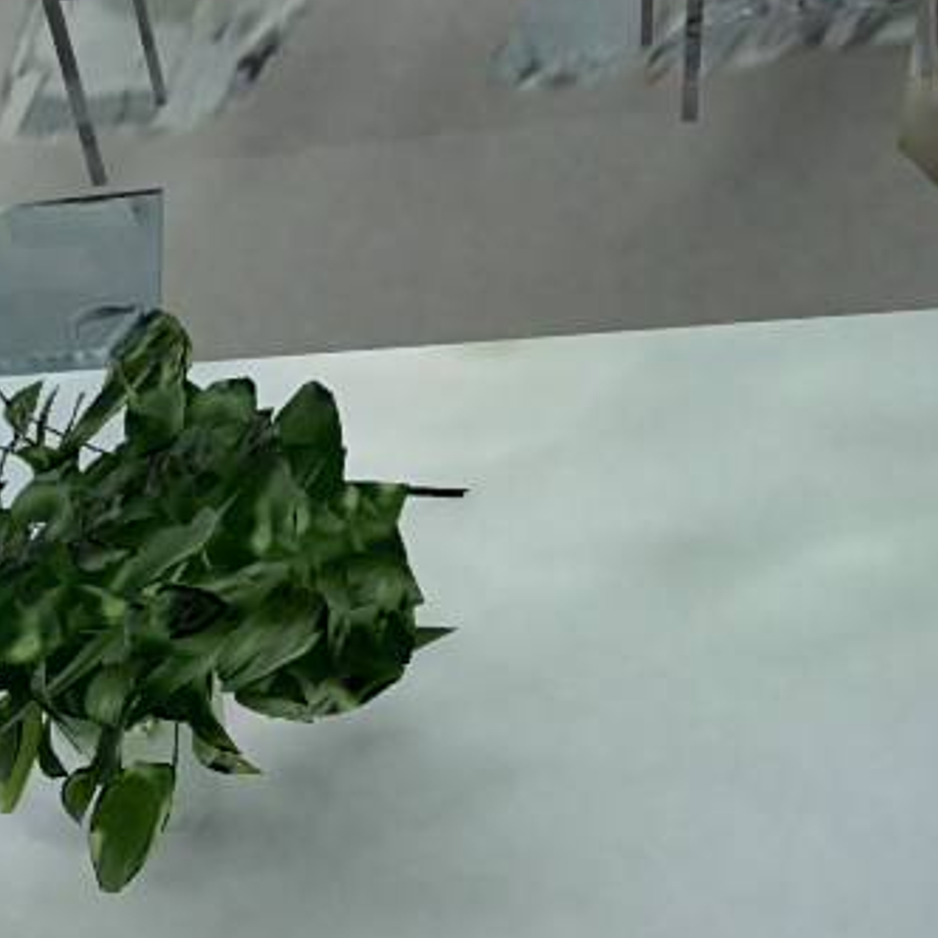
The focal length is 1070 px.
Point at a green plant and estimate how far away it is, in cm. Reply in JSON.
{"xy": [173, 606], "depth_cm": 53.6}
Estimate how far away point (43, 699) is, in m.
0.516
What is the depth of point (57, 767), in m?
0.607
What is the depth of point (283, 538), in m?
0.578
